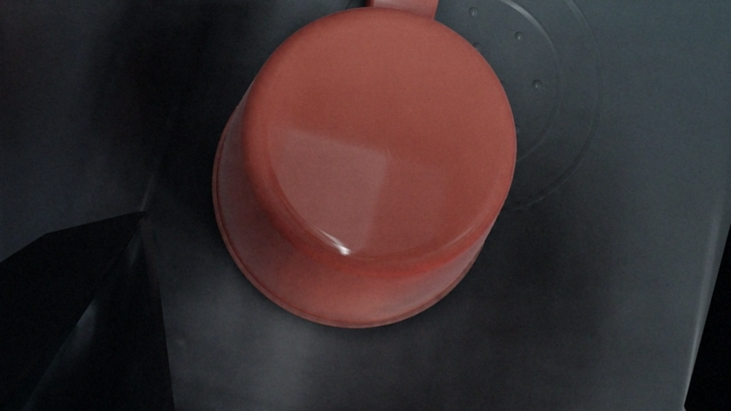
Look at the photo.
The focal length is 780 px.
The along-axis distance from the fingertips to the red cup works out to 0.041 m.
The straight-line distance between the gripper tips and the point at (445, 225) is 0.044 m.
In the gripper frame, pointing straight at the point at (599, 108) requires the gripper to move down.
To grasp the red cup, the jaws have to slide left.
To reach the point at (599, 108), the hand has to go right.
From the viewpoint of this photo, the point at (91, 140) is 0.149 m away.
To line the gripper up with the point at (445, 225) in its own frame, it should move 0.004 m to the right and 0.011 m down.
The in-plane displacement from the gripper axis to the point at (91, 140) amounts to 0.060 m to the left and 0.010 m down.
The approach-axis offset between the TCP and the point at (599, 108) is 0.100 m.
